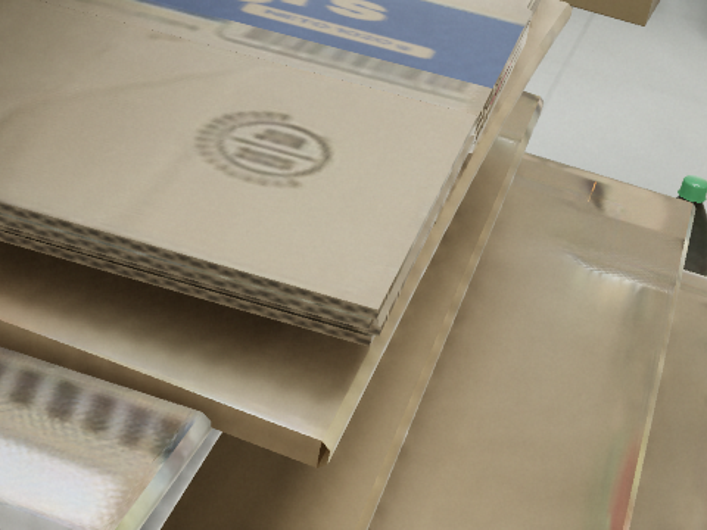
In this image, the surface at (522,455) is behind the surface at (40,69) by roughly 10.3 cm.
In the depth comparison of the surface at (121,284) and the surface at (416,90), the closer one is the surface at (121,284).
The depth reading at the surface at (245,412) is 26.6 cm.
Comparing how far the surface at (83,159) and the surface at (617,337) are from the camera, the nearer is the surface at (83,159).
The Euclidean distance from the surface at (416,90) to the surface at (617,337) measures 18.9 cm.
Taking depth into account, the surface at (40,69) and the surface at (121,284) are 6.6 cm apart.
